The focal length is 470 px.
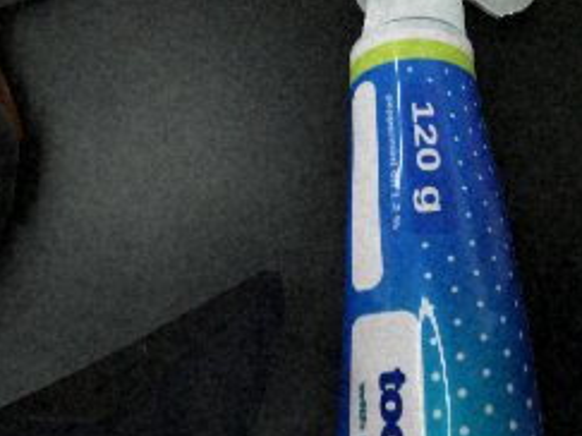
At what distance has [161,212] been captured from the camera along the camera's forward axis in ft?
0.463

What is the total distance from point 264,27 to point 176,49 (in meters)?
0.028

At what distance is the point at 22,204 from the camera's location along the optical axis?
0.151 metres

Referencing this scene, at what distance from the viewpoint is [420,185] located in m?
0.092

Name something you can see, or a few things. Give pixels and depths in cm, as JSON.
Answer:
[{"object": "toothpaste tube", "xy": [451, 403], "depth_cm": 8.2}]

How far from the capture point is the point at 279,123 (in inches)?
5.59

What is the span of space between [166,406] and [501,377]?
54mm

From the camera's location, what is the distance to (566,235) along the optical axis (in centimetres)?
11.2

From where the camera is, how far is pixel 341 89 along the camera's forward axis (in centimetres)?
14.1

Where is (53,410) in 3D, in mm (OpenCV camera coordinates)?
(-23, 20, 64)

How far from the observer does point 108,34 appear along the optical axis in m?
0.166

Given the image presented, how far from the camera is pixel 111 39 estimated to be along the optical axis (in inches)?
6.50

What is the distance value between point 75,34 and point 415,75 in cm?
12.0

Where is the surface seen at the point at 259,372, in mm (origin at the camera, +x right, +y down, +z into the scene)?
(-3, 27, 96)

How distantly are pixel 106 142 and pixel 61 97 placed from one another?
0.023 metres
